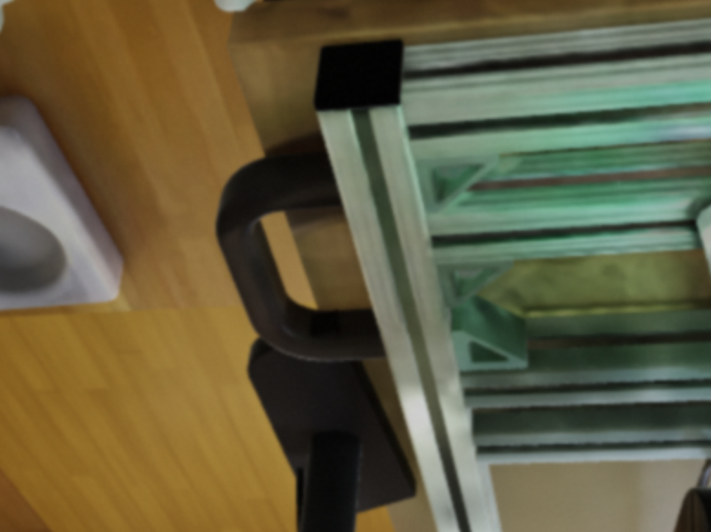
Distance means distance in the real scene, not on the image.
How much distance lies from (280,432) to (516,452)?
0.493ft

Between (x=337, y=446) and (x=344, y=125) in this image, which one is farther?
(x=337, y=446)

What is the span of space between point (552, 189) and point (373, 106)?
104 mm

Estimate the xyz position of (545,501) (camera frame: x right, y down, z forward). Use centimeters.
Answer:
(13.5, 16.7, 84.6)

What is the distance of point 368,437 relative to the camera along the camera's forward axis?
29.93 inches

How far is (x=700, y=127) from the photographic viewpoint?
500 mm

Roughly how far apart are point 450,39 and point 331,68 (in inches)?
2.15

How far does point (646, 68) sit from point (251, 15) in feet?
0.599

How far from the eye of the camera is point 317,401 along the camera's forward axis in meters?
0.725

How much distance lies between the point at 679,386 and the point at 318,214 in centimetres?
22.3

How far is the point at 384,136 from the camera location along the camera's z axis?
517 millimetres

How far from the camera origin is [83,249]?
1.979 metres

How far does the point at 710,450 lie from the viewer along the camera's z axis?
70.5cm

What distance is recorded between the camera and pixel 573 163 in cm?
56.2

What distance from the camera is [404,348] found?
64.4cm

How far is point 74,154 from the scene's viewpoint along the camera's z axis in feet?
6.270

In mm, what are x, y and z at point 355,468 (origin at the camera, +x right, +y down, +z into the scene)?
(0, 127, 746)

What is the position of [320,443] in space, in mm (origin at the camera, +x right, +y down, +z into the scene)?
(-22, 112, 750)

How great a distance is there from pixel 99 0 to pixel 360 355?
112.8 cm
